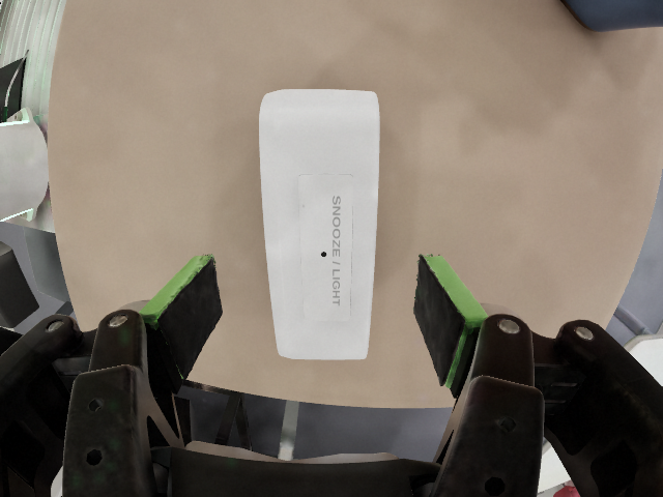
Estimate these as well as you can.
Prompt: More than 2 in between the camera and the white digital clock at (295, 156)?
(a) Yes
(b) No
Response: (a)

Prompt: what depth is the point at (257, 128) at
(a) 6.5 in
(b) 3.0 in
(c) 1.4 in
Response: (a)

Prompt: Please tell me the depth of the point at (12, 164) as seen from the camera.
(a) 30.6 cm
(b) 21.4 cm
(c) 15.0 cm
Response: (b)

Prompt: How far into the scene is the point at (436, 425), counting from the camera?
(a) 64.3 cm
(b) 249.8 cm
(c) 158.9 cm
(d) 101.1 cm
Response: (c)

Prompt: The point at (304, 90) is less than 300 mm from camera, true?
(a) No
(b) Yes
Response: (b)

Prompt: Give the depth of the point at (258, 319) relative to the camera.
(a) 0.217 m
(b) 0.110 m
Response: (a)

